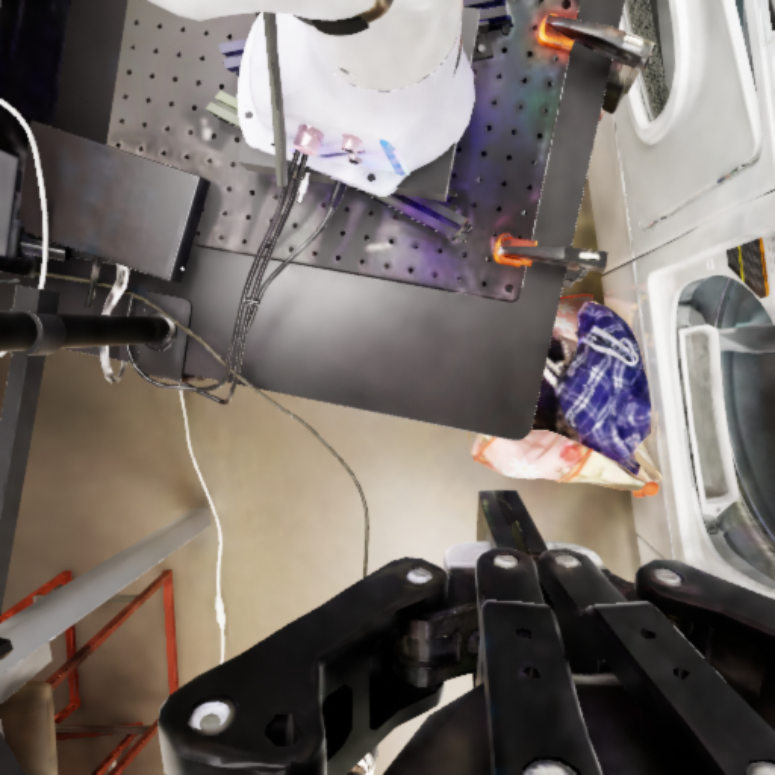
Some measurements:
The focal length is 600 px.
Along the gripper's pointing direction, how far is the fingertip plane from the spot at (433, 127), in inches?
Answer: 15.3in
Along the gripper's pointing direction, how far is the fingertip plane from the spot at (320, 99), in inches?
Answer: 14.1in
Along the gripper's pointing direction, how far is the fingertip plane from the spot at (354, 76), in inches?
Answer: 11.5in
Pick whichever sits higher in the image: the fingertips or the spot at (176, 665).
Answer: the fingertips
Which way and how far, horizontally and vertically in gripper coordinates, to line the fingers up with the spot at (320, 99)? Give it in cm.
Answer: 8.2cm to the left / 19.2cm up
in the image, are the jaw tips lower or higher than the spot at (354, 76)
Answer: lower
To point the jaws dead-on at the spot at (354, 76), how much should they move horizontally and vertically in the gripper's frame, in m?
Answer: 0.051m to the left / 0.192m up
